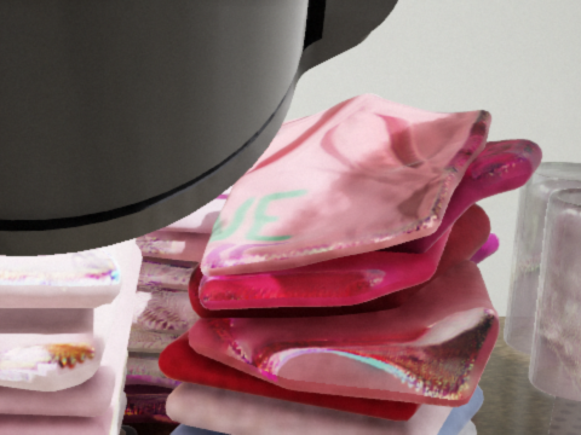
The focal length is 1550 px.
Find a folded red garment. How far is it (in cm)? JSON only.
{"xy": [402, 271], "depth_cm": 68.1}
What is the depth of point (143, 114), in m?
0.29
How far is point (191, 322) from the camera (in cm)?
88.5
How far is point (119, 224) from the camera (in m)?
0.32
